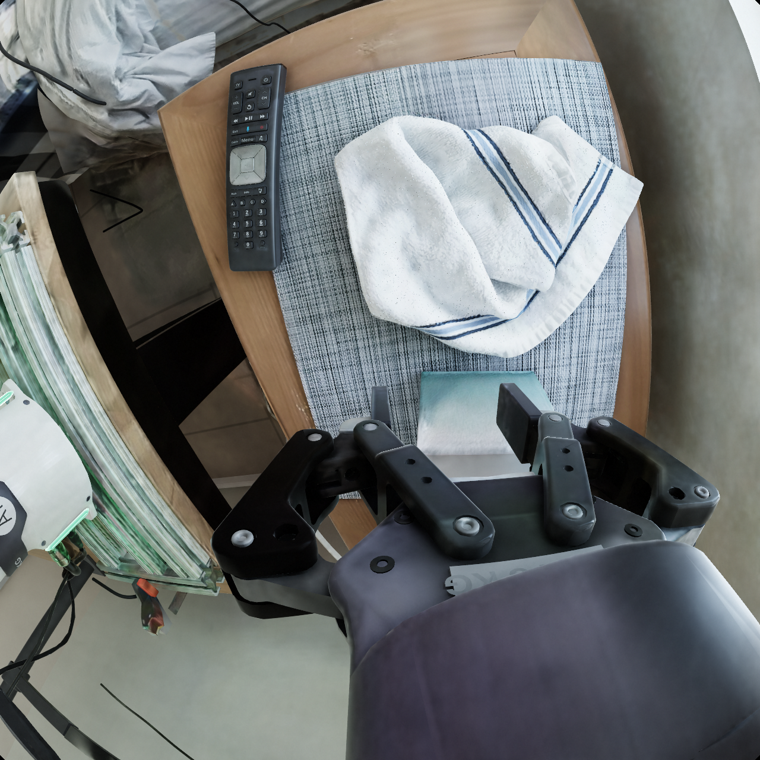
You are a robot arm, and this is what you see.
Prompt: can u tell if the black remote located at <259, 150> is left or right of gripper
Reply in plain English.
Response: left

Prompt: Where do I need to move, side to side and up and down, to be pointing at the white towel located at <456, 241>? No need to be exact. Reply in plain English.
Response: Approximately 3 centimetres to the right and 7 centimetres up.

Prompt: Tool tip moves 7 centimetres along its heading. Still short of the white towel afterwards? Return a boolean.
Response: true

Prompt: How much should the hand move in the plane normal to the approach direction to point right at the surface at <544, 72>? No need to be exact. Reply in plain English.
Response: The sideways and vertical offset from the gripper's axis to the surface at <544, 72> is 11 centimetres to the right and 24 centimetres up.

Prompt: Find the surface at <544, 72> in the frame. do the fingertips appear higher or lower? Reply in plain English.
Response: In the frame, the fingertips appear lower than the surface at <544, 72>.

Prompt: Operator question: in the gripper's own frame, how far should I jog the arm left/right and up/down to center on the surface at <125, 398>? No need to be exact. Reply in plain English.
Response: The sideways and vertical offset from the gripper's axis to the surface at <125, 398> is 32 centimetres to the left and 7 centimetres down.

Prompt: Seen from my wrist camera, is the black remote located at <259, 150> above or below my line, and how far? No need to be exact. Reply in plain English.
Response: Offset is 16 centimetres up.

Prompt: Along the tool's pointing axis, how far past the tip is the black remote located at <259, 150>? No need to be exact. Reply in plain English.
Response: Looks like 14 centimetres.

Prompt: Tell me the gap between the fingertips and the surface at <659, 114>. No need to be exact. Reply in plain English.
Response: That's about 40 centimetres.

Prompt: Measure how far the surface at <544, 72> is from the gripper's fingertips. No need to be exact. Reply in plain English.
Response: About 29 centimetres straight-line.

